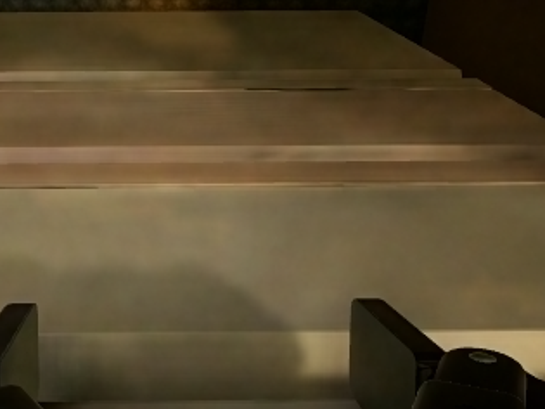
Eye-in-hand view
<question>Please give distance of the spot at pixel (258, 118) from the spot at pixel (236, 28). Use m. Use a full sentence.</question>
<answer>Measured point to point, the spot at pixel (258, 118) and the spot at pixel (236, 28) are 0.257m apart.</answer>
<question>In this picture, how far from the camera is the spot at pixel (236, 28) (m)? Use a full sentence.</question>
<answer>From where the picture was taken, the spot at pixel (236, 28) is about 0.562m away.</answer>
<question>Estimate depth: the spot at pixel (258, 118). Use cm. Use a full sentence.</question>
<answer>The range from the camera to the spot at pixel (258, 118) is 33.1cm.</answer>
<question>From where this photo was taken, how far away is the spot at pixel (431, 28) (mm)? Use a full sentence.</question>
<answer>The spot at pixel (431, 28) sits 699mm from the camera.</answer>
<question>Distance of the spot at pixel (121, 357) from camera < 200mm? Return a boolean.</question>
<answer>True</answer>
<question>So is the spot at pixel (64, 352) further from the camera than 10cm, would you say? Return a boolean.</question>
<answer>True</answer>
